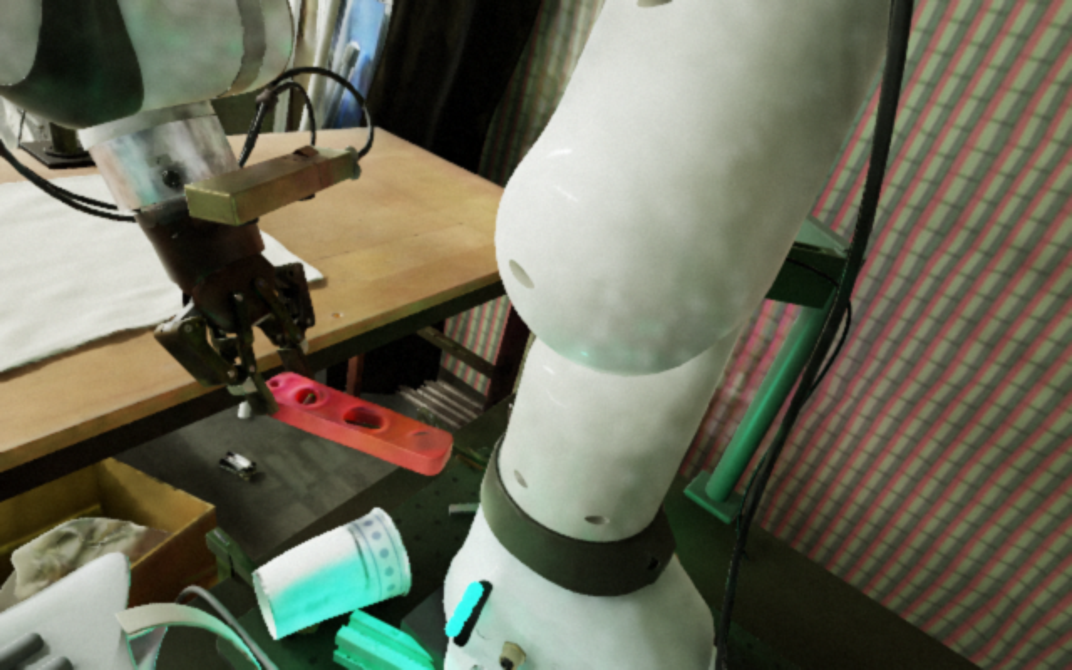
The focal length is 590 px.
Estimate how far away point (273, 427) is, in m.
1.651
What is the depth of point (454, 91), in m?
1.359
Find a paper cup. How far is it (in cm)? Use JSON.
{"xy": [309, 585], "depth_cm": 41.3}
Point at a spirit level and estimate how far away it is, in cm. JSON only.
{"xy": [426, 453], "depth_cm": 47.7}
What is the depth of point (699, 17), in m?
0.198
